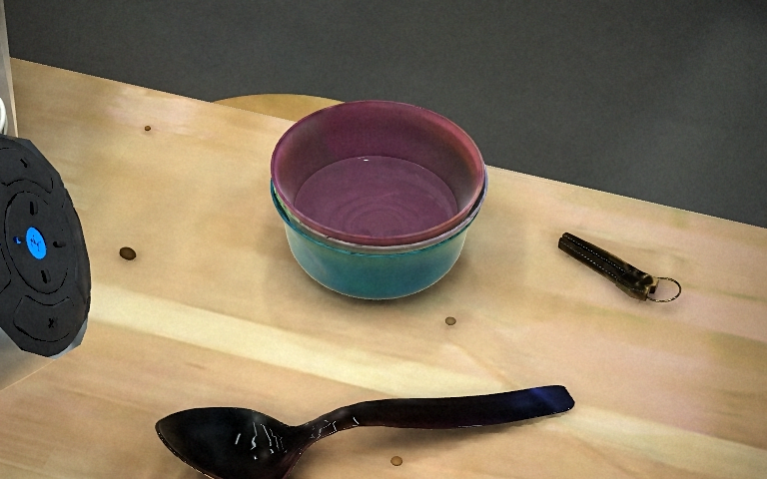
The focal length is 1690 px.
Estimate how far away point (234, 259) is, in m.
0.981
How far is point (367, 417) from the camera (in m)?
0.863
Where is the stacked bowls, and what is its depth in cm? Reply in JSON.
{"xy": [304, 229], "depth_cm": 92.3}
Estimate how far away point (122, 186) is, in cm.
102.5
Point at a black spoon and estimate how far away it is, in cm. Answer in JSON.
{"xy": [259, 442], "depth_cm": 87.6}
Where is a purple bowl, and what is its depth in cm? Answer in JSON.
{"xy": [329, 165], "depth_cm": 99.7}
